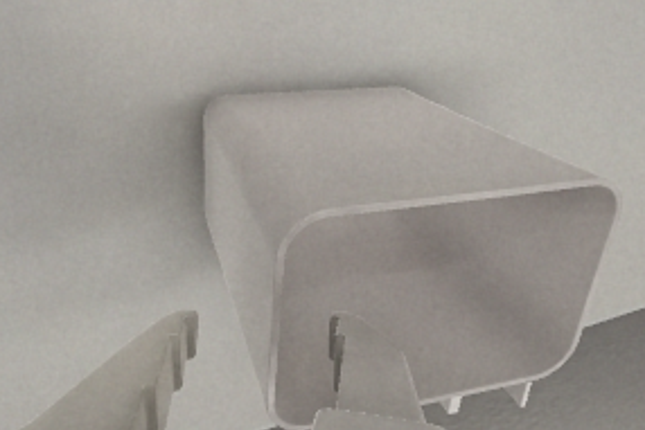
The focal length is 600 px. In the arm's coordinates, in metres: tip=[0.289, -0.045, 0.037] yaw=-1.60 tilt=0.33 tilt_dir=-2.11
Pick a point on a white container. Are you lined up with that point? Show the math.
White container: at (341, 221)
Spot straight below the gripper: (189, 167)
Error right in the image ≈ 0.059 m
Error up in the image ≈ -0.027 m
Image right, in the arm's axes = (cos(yaw), sin(yaw)) = (cos(-1.60), sin(-1.60)) = (-0.029, -1.000)
Image up, in the arm's axes = (-sin(yaw), cos(yaw)) = (1.000, -0.029)
Move = error right * image right + error up * image up = 0.059 * (-0.029, -1.000) + (-0.027) * (1.000, -0.029) = (-0.029, -0.058) m
Goal = tip + move = (0.289, -0.045) + (-0.029, -0.058) = (0.260, -0.103) m
Distance to move = sqrt((-0.029)^2 + (-0.058)^2) = 0.065 m
Lined up (within 0.02 m)? 0.065 >= 0.02, so no
